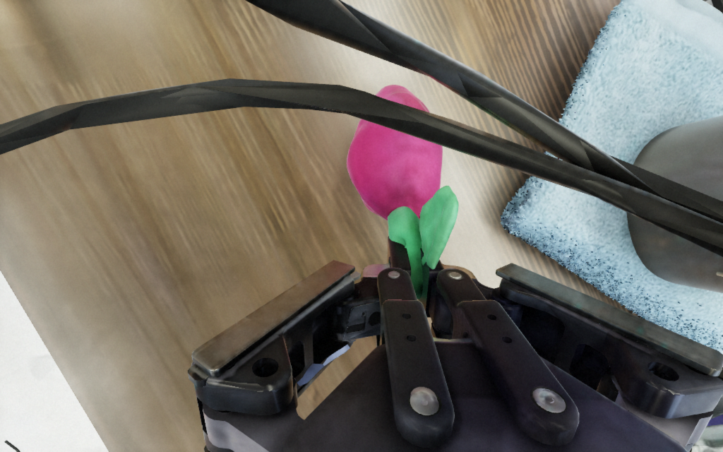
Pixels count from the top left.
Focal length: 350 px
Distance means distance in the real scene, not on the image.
(1) Can you estimate how far the point at (160, 78) is from the point at (379, 158)?
Solution: Around 13.6 centimeters.
(2) Can you estimate how far the point at (215, 135) is from the point at (215, 351)?
Solution: Around 14.9 centimeters.
(3) Can you estimate how far the point at (625, 283) is from the point at (147, 342)?
Solution: Around 27.4 centimeters.
(4) Is it the point at (160, 78) or the point at (215, 351) that's farther from the camera?
Solution: The point at (160, 78).
(5) camera to the point at (379, 158) distance pls
Solution: Around 15.2 centimeters.
